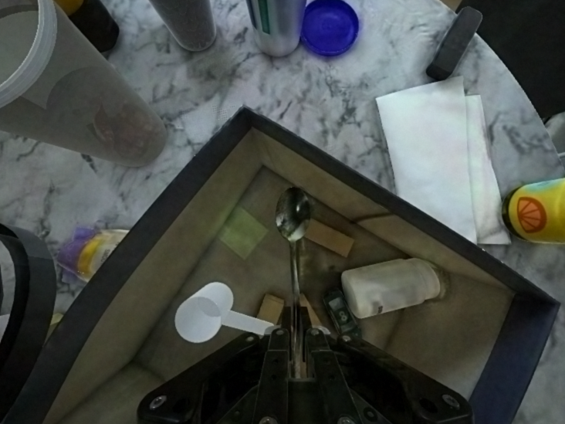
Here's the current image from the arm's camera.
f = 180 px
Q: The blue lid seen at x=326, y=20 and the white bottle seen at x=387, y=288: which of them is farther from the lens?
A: blue lid
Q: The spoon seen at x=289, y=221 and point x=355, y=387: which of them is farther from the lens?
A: spoon seen at x=289, y=221
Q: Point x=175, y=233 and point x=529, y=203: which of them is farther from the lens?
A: point x=529, y=203
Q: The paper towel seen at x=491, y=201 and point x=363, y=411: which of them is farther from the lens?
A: paper towel seen at x=491, y=201
